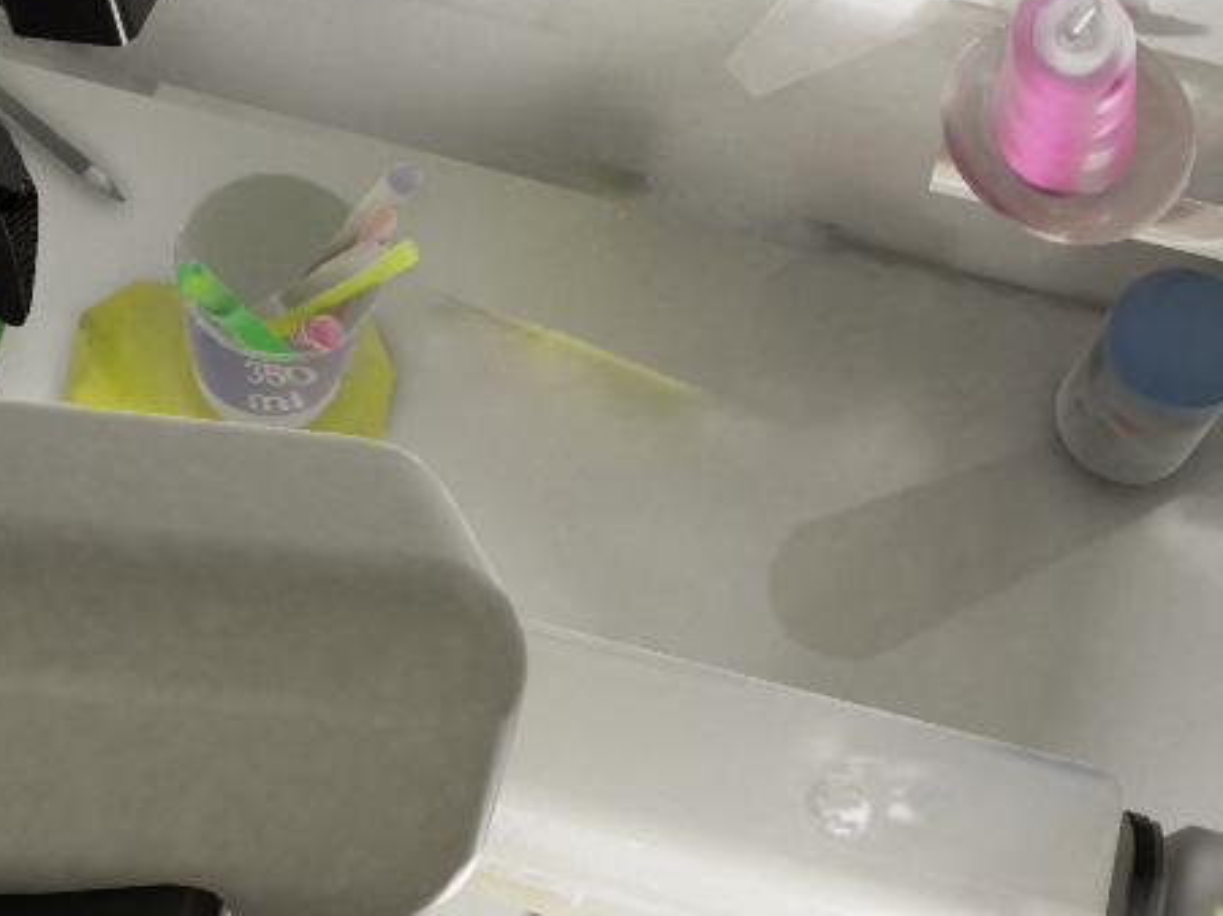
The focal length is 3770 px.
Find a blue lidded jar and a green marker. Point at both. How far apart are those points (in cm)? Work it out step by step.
Blue lidded jar: at (1085, 392), depth ≈ 158.7 cm
Green marker: at (218, 303), depth ≈ 151.5 cm
Gap across the image ≈ 36.4 cm
Depth gap = 158.7 - 151.5 = 7.2 cm
Total distance = √(gap across the image² + depth gap²) = √(36.4² + 7.2²) = 37.1 cm
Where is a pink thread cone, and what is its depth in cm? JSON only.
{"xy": [1077, 139], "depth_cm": 136.1}
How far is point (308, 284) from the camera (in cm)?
152.7
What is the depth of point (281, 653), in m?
0.78
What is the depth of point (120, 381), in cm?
159.5
